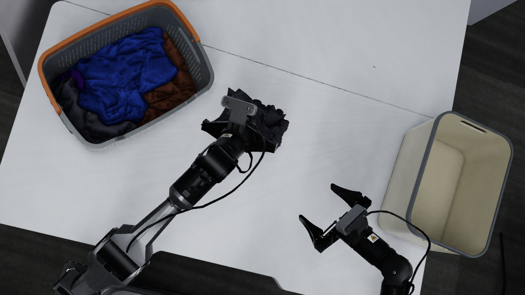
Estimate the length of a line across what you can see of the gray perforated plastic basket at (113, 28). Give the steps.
Real size ≈ 38.5 cm
Edge pixels: (54, 110), (199, 37)
Size in pixels = √((199 - 54)² + (110 - 37)²) = 162 px
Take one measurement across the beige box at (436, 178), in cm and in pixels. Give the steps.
Real size ≈ 30.5 cm
Edge pixels: (394, 165), (501, 199)
Size in pixels = √((501 - 394)² + (199 - 165)²) = 112 px
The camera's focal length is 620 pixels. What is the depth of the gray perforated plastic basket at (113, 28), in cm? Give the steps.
Depth = focal length · real size / size in pixels = 620 · 38.5 / 162 = 147.3 cm
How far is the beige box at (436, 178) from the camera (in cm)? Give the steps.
Depth = focal length · real size / size in pixels = 620 · 30.5 / 112 = 168.8 cm
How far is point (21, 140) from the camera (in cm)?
157.7
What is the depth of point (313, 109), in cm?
180.2
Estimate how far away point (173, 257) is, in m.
2.370
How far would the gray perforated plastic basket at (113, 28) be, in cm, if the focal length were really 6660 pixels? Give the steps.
Depth = focal length · real size / size in pixels = 6660 · 38.5 / 162 = 1582.8 cm
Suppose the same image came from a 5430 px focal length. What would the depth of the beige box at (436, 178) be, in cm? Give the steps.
Depth = focal length · real size / size in pixels = 5430 · 30.5 / 112 = 1478.7 cm
